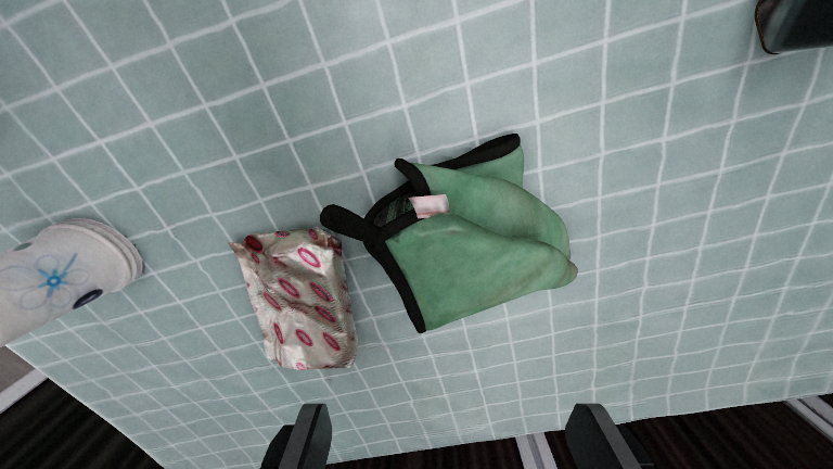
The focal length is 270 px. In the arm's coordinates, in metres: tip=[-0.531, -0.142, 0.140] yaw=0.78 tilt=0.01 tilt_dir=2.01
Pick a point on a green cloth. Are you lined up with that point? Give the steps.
Green cloth: pixel (482, 242)
Where the gripper would land: (434, 268)
Offset right in the image: about 0.029 m
Offset up in the image: about 0.021 m
Image right, in the arm's axes = (cos(yaw), sin(yaw)) = (cos(0.78), sin(0.78)) = (0.711, 0.703)
Image up, in the arm's axes = (-sin(yaw), cos(yaw)) = (-0.703, 0.711)
Move = offset right * image right + offset up * image up = 0.029 * (0.711, 0.703) + 0.021 * (-0.703, 0.711) = (0.006, 0.035) m
Goal = tip + move = (-0.531, -0.142) + (0.006, 0.035) = (-0.525, -0.107) m
Length of the move = sqrt(0.006^2 + 0.035^2) = 0.036 m
Lined up (within 0.02 m)? 0.036 >= 0.02, so no
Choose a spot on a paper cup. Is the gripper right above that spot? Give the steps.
Paper cup: pixel (131, 260)
Where the gripper would land: (434, 268)
Offset right in the image: about -0.278 m
Offset up in the image: about -0.037 m (measured parallel to the ground, though from here the point appears above the landing spot)
Image right, in the arm's axes = (cos(yaw), sin(yaw)) = (cos(0.78), sin(0.78)) = (0.711, 0.703)
Image up, in the arm's axes = (-sin(yaw), cos(yaw)) = (-0.703, 0.711)
Move = offset right * image right + offset up * image up = -0.278 * (0.711, 0.703) + (-0.037) * (-0.703, 0.711) = (-0.172, -0.222) m
Goal = tip + move = (-0.531, -0.142) + (-0.172, -0.222) = (-0.703, -0.364) m
Length of the move = sqrt((-0.172)^2 + (-0.222)^2) = 0.281 m
Lined up (within 0.02 m)? 0.281 >= 0.02, so no
